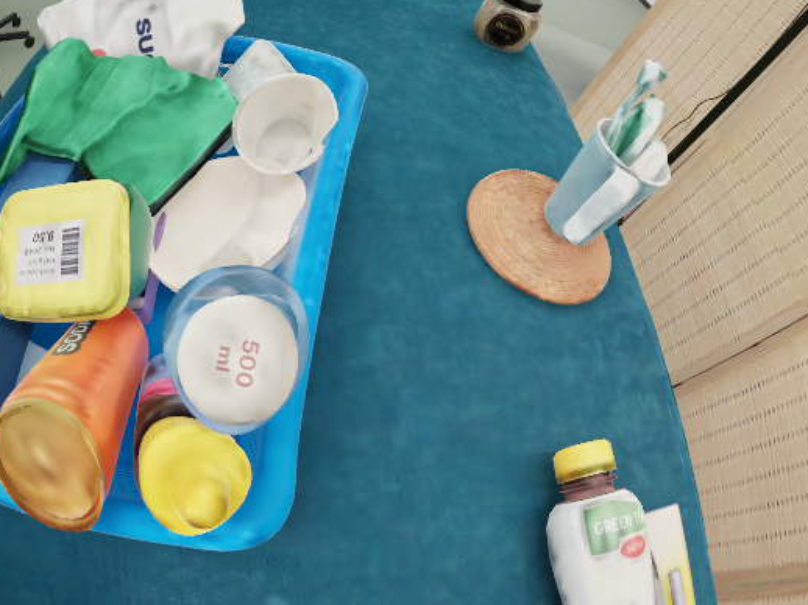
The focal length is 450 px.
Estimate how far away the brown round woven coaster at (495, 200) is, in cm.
42.8
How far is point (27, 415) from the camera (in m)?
0.10
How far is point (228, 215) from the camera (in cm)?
29.7
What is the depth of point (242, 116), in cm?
26.4
